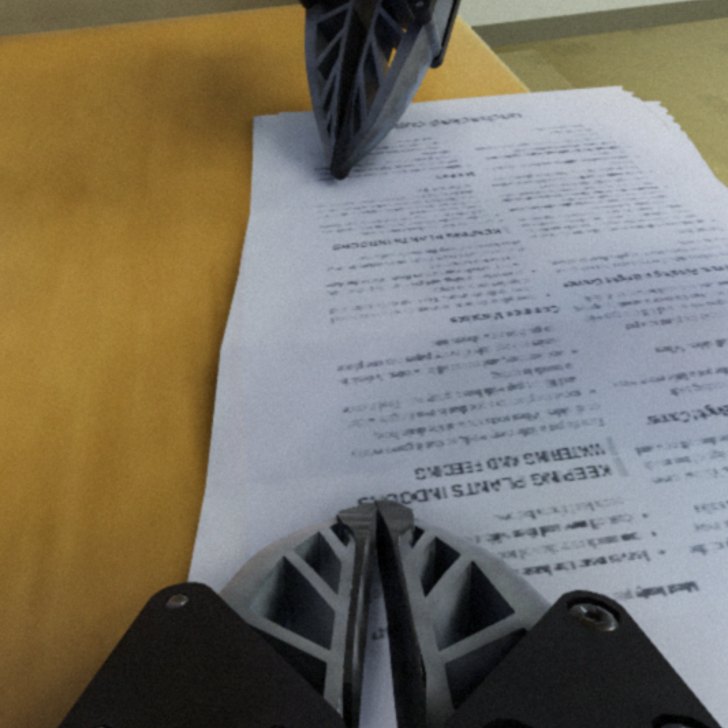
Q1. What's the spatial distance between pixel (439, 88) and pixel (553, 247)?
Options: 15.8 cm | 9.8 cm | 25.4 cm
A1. 15.8 cm

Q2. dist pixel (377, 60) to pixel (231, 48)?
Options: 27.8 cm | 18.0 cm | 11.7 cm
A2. 18.0 cm

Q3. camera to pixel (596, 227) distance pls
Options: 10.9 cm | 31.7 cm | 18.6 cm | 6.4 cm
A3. 18.6 cm

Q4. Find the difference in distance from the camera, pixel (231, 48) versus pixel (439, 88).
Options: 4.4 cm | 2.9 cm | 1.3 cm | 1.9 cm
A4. 4.4 cm

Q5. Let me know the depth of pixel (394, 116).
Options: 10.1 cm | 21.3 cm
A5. 21.3 cm

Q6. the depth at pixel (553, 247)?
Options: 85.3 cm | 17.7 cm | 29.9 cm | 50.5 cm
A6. 17.7 cm

